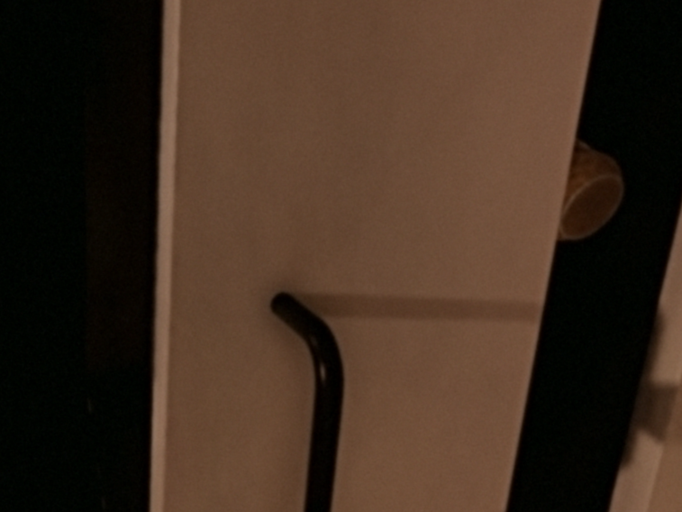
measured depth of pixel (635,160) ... 0.363 metres
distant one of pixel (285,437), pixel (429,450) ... pixel (429,450)
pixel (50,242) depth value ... 0.618 metres
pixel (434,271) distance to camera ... 0.170 metres
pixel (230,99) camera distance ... 0.126 metres
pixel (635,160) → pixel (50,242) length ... 0.599 metres
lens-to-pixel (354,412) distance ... 0.167 metres
